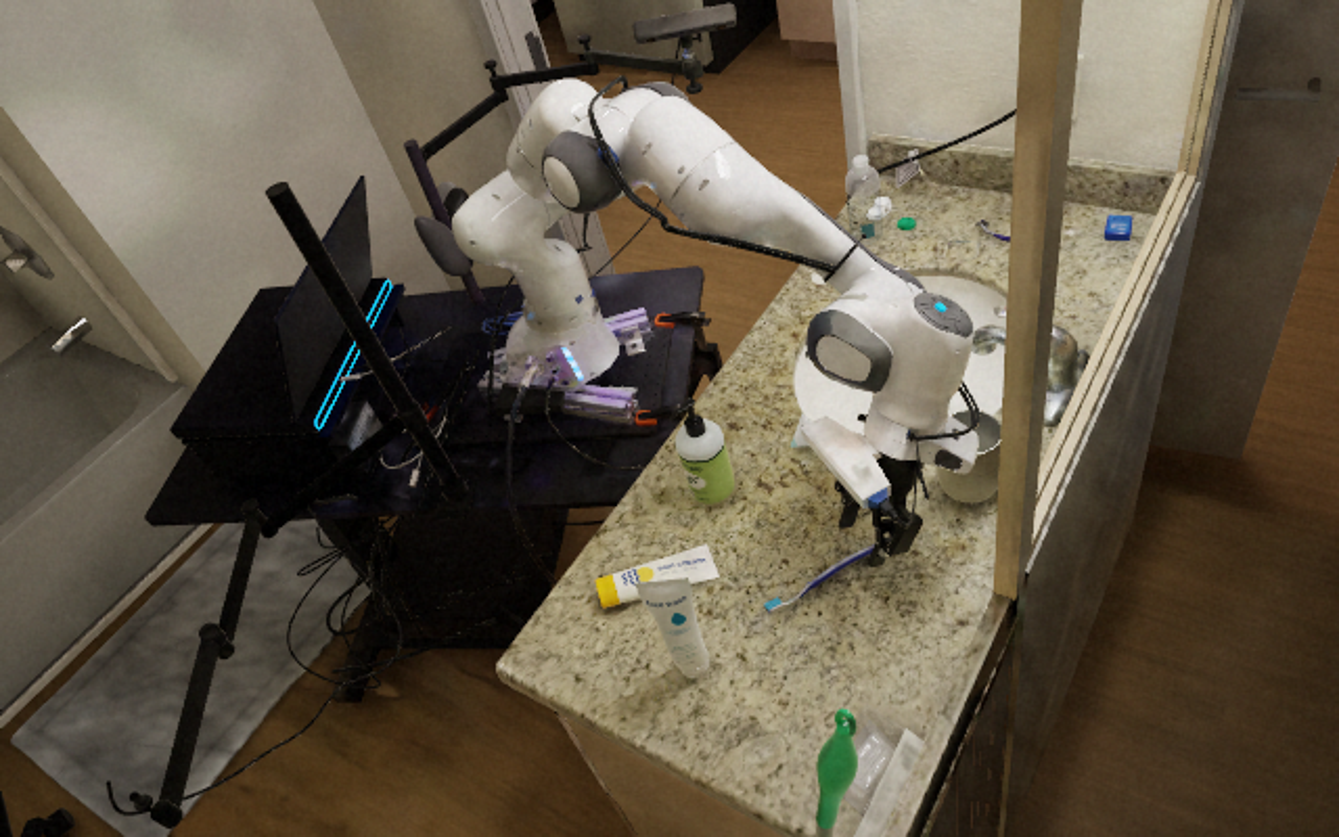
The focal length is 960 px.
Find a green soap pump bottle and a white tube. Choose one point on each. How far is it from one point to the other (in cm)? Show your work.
Green soap pump bottle: pixel (708, 473), depth ~ 131.2 cm
White tube: pixel (685, 568), depth ~ 128.6 cm
Offset in the image plane ~ 12.9 cm
Depth offset = 131.2 - 128.6 = 2.6 cm
Total distance = sqrt(offset in the image plane**2 + depth offset**2) = sqrt(12.9**2 + 2.6**2) = 13.2 cm
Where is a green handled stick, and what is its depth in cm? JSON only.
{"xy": [833, 773], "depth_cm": 77.2}
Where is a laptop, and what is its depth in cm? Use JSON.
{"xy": [302, 358], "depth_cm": 163.6}
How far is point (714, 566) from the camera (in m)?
1.291
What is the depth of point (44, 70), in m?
1.987
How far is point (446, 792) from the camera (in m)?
2.055
